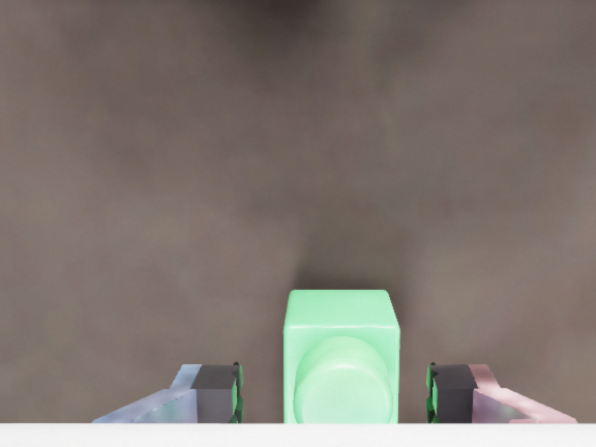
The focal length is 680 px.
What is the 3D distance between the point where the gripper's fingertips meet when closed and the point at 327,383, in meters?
0.008

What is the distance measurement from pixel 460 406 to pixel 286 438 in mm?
54

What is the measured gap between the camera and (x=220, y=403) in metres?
0.157

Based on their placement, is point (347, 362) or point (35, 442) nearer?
point (35, 442)

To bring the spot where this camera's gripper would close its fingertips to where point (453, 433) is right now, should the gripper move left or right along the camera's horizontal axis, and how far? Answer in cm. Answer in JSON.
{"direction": "right", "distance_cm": 1.7}

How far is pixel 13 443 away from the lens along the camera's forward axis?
116 mm

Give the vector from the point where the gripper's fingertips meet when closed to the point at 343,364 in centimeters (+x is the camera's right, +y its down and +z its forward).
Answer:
(0.2, -0.8, -0.6)

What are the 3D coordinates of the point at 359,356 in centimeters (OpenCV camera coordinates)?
(1.5, 3.3, 17.1)

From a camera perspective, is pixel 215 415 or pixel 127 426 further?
pixel 215 415

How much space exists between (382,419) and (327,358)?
0.020m

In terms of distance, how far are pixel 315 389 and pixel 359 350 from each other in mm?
16

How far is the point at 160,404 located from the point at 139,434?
0.030m

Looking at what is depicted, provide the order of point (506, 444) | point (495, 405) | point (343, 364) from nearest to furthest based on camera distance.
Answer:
1. point (506, 444)
2. point (495, 405)
3. point (343, 364)

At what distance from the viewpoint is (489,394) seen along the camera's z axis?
5.83 inches

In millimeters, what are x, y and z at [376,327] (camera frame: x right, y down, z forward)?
(21, 28, 183)

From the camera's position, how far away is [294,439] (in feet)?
0.377

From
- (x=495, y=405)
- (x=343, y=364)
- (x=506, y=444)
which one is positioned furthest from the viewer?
(x=343, y=364)

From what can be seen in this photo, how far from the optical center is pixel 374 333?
0.183 metres

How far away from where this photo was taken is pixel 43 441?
0.383 ft

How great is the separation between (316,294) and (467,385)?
0.068 m

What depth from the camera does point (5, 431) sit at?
0.120 m

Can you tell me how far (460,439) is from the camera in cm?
11.3

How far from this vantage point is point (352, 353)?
0.172 meters

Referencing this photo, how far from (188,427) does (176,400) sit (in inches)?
1.20

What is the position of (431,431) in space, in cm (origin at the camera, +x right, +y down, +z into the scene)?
(2.3, 3.6, 11.6)
